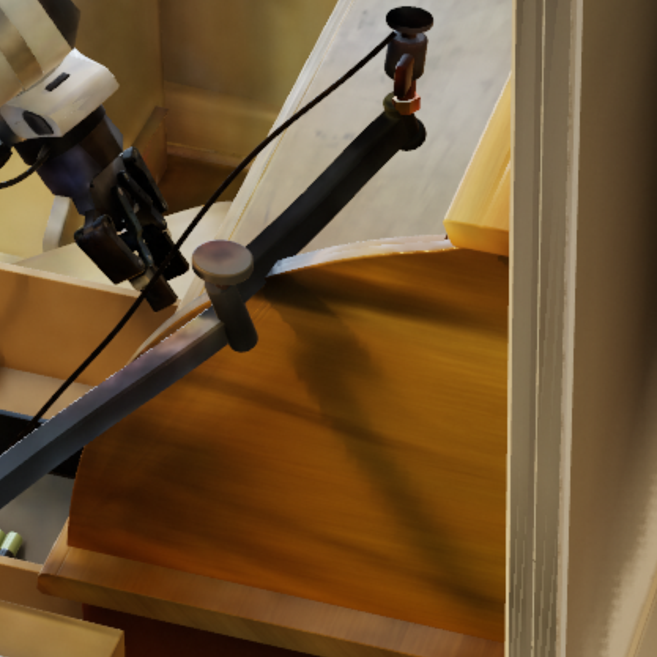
Taking depth into account, what's the distance between pixel (103, 125) and pixel (624, 10)?
134 cm

So which is further, pixel (564, 46) or pixel (361, 615)?
pixel (361, 615)

Say how far pixel (270, 267) is from pixel (233, 293).
4 cm

